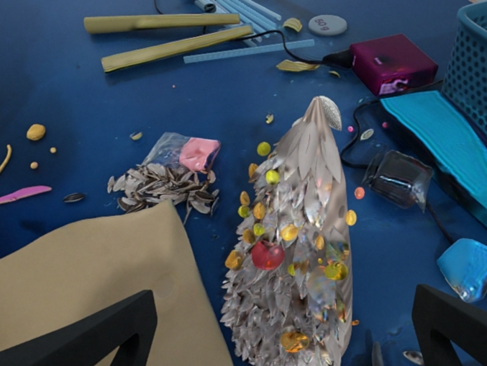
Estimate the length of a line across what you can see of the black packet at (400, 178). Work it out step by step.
Actual span ≈ 6.4 cm
Edge pixels: (370, 162), (426, 193)
Span in the image = √((426 - 370)² + (193 - 162)²) = 64 px
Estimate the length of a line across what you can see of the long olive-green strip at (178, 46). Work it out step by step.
Actual span ≈ 23.0 cm
Edge pixels: (102, 66), (253, 28)
Span in the image = √((253 - 102)² + (66 - 28)²) = 156 px
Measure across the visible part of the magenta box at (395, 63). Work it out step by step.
Actual span ≈ 9.9 cm
Edge pixels: (354, 72), (429, 57)
Span in the image = √((429 - 354)² + (72 - 57)²) = 76 px
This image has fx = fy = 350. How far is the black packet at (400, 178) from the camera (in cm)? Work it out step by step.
Distance = focal length · actual span / span in the image = 350 · 6.4 / 64 = 35.0 cm
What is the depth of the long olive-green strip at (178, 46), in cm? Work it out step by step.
Distance = focal length · actual span / span in the image = 350 · 23.0 / 156 = 51.6 cm
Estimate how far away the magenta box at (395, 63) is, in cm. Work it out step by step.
Distance = focal length · actual span / span in the image = 350 · 9.9 / 76 = 45.6 cm
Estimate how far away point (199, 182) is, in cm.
37.7
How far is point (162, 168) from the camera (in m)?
0.38
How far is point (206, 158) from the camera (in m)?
0.37
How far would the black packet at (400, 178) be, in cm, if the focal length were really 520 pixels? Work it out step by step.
Distance = focal length · actual span / span in the image = 520 · 6.4 / 64 = 52.0 cm
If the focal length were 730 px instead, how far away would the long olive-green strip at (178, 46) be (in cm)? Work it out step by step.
Distance = focal length · actual span / span in the image = 730 · 23.0 / 156 = 107.6 cm
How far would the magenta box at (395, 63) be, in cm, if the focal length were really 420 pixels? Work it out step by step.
Distance = focal length · actual span / span in the image = 420 · 9.9 / 76 = 54.7 cm
